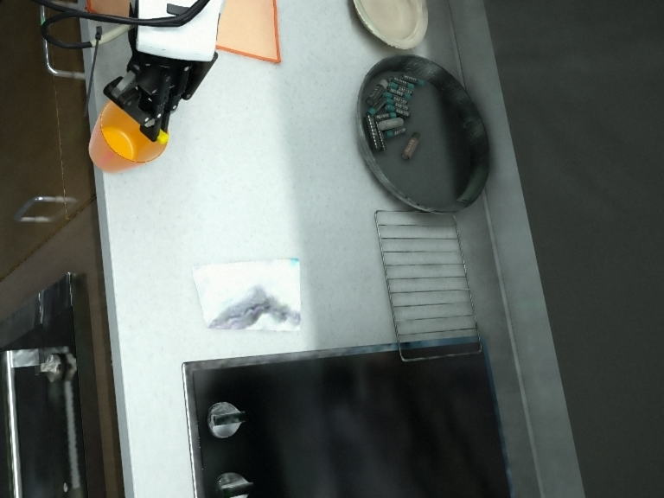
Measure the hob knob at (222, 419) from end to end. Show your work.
Actual size: about 4.0 cm
Endpoints: (210, 433), (234, 407)
Apparent size = sqrt((234 - 210)^2 + (433 - 407)^2) = 35 px
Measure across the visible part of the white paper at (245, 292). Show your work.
Actual size: about 8.4 cm
Endpoints: (245, 262), (247, 329)
Apparent size = sqrt((247 - 245)^2 + (329 - 262)^2) = 67 px
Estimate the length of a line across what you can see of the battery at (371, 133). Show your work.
Actual size: about 5.1 cm
Endpoints: (367, 115), (376, 149)
Apparent size = sqrt((376 - 367)^2 + (149 - 115)^2) = 35 px
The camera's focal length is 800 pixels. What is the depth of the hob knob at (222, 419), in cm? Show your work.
Distance = focal length * actual size / apparent size = 800 * 4.0 / 35 = 91.4 cm
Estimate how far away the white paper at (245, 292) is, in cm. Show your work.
Distance = focal length * actual size / apparent size = 800 * 8.4 / 67 = 100.3 cm
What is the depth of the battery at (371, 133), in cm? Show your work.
Distance = focal length * actual size / apparent size = 800 * 5.1 / 35 = 116.6 cm
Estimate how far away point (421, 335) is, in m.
1.141
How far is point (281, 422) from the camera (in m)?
0.969
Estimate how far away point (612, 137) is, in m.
0.415
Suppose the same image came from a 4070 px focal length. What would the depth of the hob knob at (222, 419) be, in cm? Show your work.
Distance = focal length * actual size / apparent size = 4070 * 4.0 / 35 = 465.1 cm
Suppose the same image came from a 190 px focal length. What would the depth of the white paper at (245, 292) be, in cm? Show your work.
Distance = focal length * actual size / apparent size = 190 * 8.4 / 67 = 23.8 cm
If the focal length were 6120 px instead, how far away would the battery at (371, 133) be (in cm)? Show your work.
Distance = focal length * actual size / apparent size = 6120 * 5.1 / 35 = 891.8 cm
